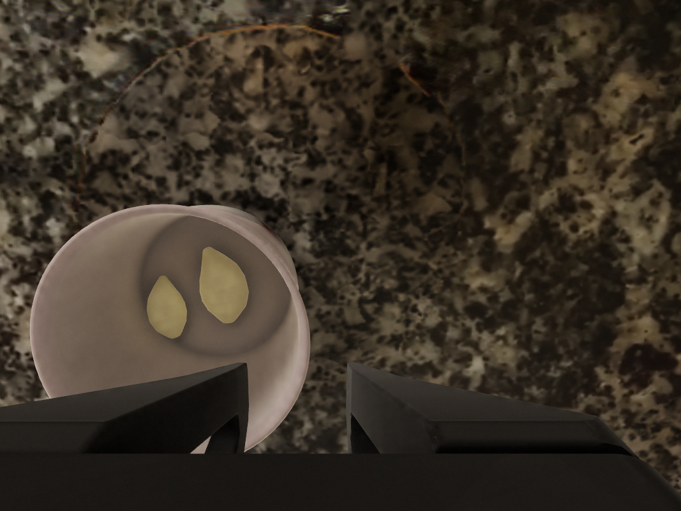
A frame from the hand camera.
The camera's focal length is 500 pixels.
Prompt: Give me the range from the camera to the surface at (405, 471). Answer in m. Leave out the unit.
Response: 0.042

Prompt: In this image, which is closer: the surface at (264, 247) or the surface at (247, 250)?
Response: surface at (264, 247)

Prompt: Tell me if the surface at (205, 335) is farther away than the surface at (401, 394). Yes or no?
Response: Yes

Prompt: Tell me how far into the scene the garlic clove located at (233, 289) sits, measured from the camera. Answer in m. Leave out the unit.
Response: 0.237

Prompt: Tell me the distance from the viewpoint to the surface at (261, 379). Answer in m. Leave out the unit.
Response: 0.224

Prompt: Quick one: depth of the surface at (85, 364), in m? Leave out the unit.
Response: 0.195

